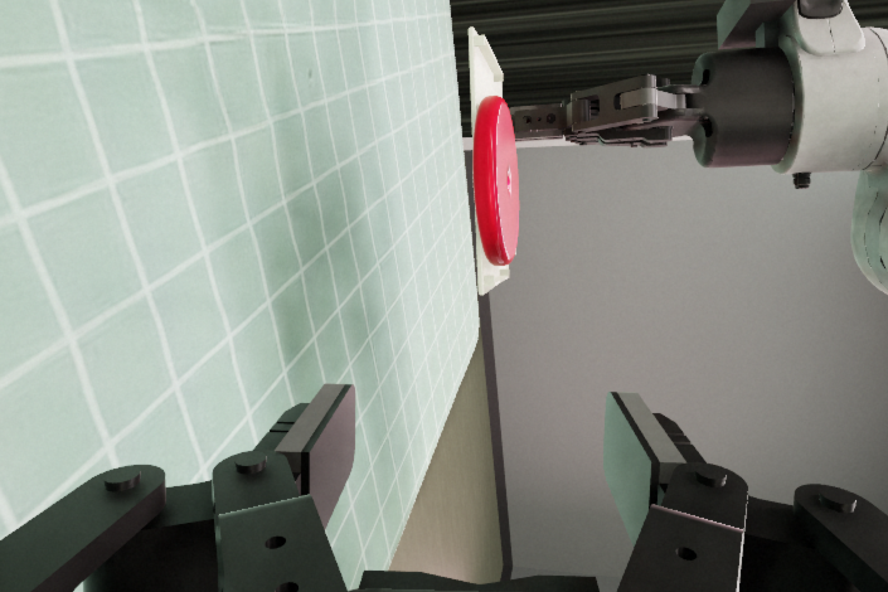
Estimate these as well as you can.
Starting from the current fingertip position, how should the arm move in the gripper frame to reach pixel 95,98 in centimetres? left 14.8; up 9.0; forward 8.8
Along the gripper frame's vertical axis, how far is the red round disc from where the gripper points in centimetres? up 6.3
How far into the scene is the red round disc, counting from the camera in centimetres? Number only. 29.7
What's the approach-axis offset to pixel 169,340 from the fingertips in centimetres? Number only. 11.3
